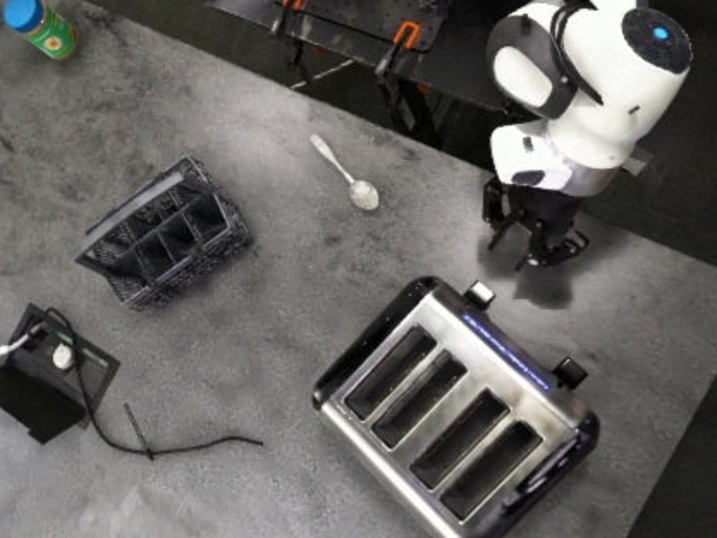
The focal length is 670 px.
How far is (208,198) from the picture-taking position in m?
1.033

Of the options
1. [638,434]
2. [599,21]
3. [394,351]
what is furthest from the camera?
[638,434]

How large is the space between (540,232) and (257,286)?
0.471 meters

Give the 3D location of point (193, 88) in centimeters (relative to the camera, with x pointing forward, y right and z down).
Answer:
(118.1, -30.0, -32.6)

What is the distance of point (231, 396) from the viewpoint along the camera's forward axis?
1076 millimetres

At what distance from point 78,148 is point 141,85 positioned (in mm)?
172

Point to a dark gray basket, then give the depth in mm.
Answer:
(183, 231), 1076 mm

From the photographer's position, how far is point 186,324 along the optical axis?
1112mm

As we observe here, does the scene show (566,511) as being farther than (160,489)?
No

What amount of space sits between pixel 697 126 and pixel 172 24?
66.68 inches

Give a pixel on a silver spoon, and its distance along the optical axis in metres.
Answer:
(363, 198), 1.078 metres

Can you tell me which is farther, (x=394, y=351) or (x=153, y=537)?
(x=153, y=537)

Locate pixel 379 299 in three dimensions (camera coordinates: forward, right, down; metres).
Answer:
(1.052, 0.028, 0.048)

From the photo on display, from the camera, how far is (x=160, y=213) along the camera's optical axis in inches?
43.16

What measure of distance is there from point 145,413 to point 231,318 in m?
0.221

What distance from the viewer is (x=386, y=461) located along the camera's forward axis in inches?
32.63

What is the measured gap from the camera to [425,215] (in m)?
1.059

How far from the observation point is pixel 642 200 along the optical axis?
193.2 centimetres

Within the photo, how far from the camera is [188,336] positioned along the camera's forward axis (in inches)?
43.62

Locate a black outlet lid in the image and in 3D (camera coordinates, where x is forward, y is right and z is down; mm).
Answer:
[36, 411], at (1099, -557, 247)

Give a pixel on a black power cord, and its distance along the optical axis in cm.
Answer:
[33, 339], 116.8 cm
